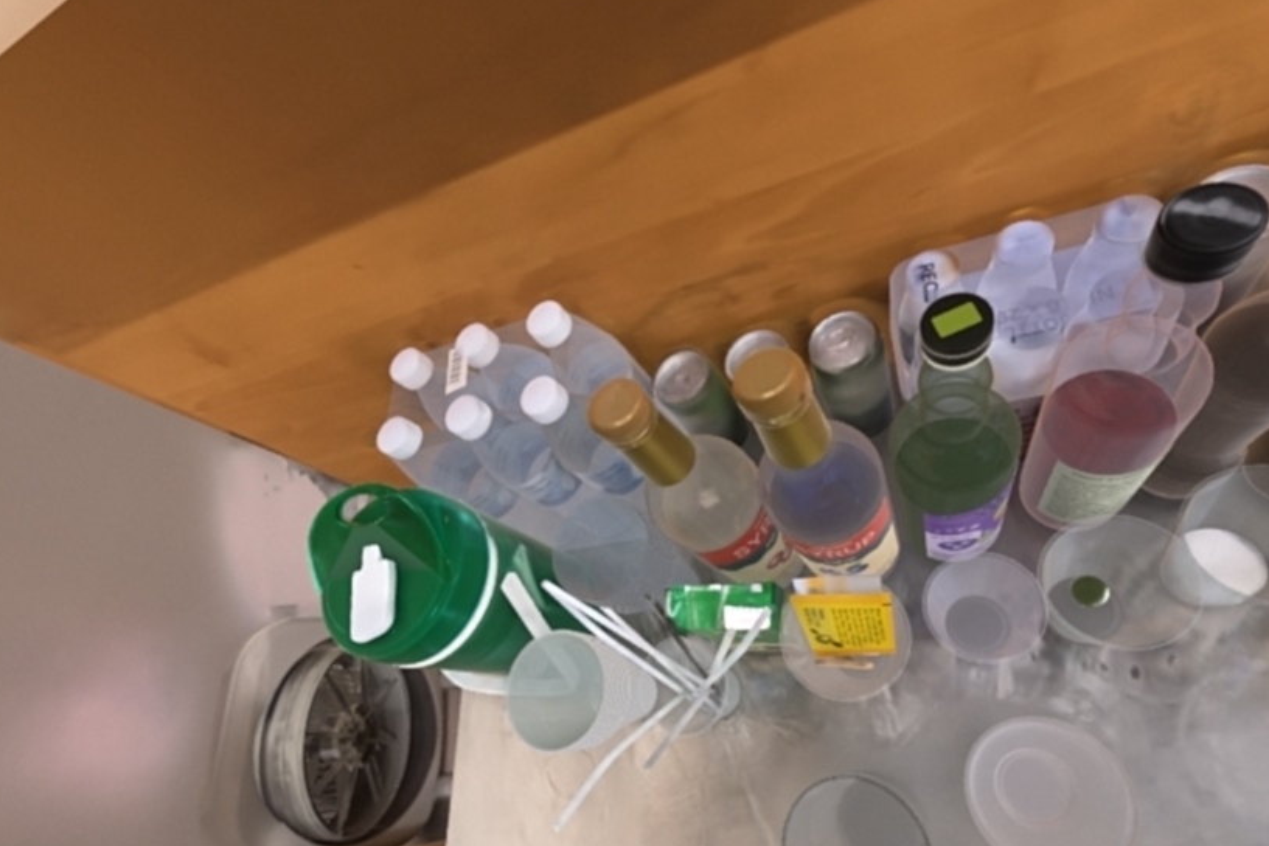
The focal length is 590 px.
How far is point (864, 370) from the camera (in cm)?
43.4
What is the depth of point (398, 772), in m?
1.367
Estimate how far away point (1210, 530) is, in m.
0.396
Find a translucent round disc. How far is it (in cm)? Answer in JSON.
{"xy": [1044, 783], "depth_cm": 39.0}
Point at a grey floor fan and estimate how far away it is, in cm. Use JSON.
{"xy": [258, 812], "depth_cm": 104.9}
